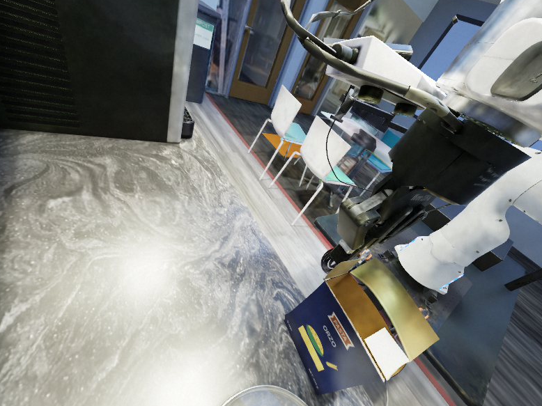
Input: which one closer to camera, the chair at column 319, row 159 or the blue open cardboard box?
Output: blue open cardboard box
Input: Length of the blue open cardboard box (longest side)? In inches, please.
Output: 6.8
